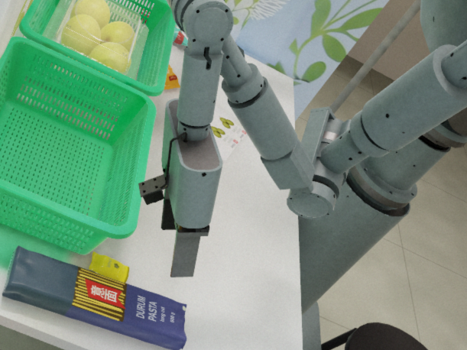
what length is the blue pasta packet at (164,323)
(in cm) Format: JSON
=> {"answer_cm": 26.0}
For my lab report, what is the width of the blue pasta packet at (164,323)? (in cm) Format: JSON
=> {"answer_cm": 7.1}
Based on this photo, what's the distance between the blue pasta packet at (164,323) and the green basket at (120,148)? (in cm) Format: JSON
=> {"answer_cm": 35.7}
